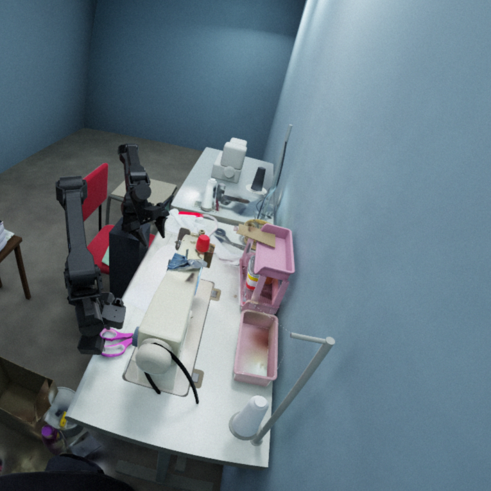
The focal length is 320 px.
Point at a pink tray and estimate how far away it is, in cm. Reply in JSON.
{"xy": [252, 365], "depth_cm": 90.2}
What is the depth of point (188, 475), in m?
1.181
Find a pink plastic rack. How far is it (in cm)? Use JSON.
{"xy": [273, 294], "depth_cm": 115.7}
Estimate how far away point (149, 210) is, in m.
1.104
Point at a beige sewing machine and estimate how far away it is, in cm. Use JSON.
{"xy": [165, 323], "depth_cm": 69.2}
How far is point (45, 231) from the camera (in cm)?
232.2
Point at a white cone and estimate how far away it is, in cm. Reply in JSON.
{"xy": [244, 419], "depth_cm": 61.2}
